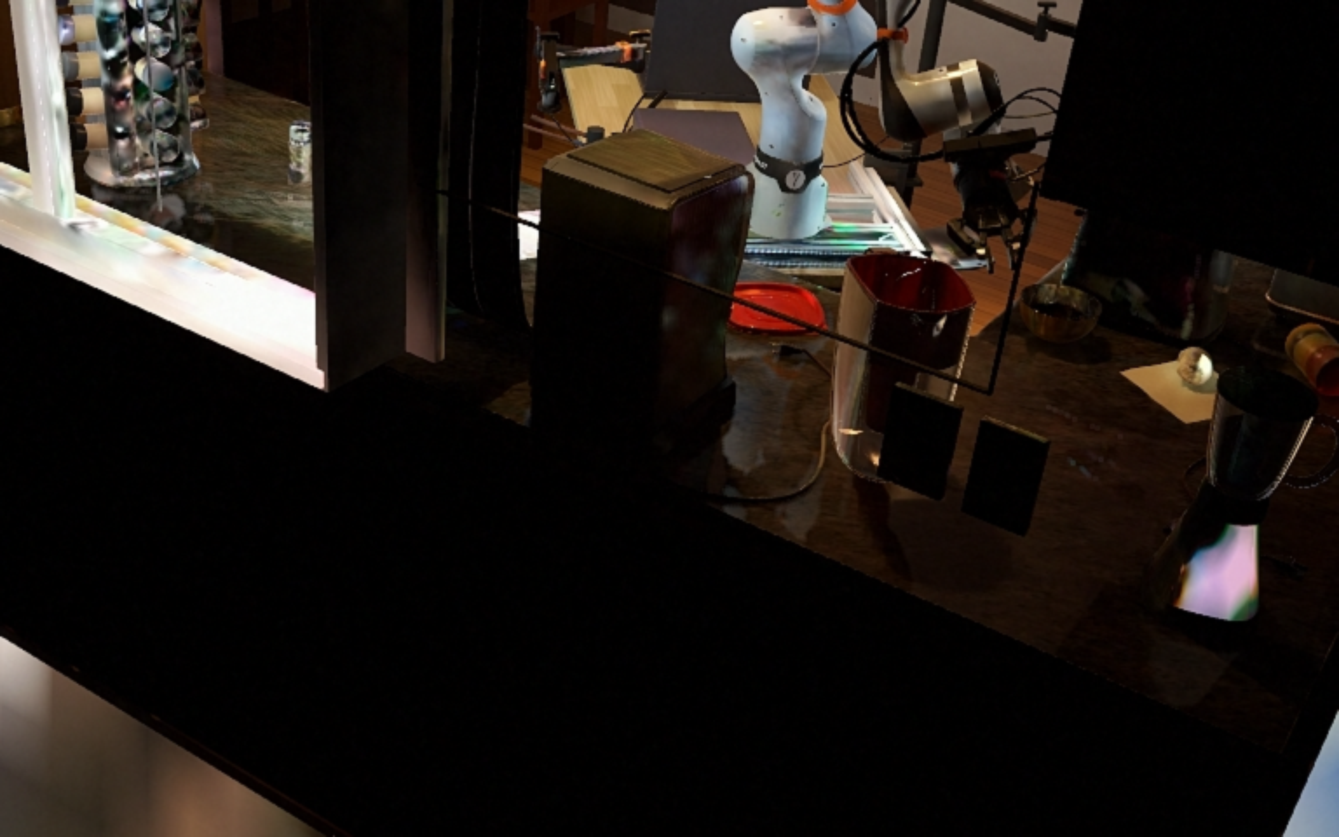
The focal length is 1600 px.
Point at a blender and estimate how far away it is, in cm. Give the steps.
Location: (1212, 541)
Edge pixels: (1192, 631), (1226, 495)
Span in the image = sqrt((1226 - 1192)**2 + (631 - 495)**2) = 140 px
True span ~ 16.5 cm
Depth = focal length * true span / span in the image = 1600 * 16.5 / 140 = 188.6 cm
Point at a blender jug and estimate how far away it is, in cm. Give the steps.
Location: (1243, 424)
Edge pixels: (1272, 369), (1272, 489)
Span in the image = 489 - 369 = 120 px
True span ~ 13.1 cm
Depth = focal length * true span / span in the image = 1600 * 13.1 / 120 = 174.7 cm
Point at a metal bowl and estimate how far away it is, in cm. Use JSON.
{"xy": [1076, 319], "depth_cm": 244.2}
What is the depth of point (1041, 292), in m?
2.45
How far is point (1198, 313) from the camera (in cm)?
239.6
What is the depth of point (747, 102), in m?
3.51
